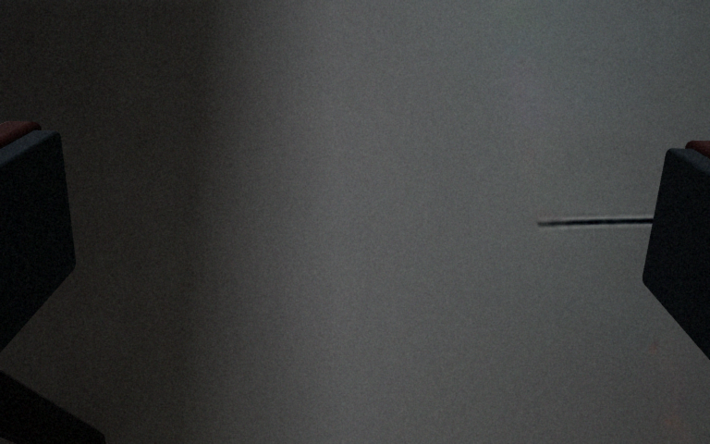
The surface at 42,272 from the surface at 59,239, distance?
6 mm
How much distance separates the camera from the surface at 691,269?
85 mm
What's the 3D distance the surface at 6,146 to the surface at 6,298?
18 mm
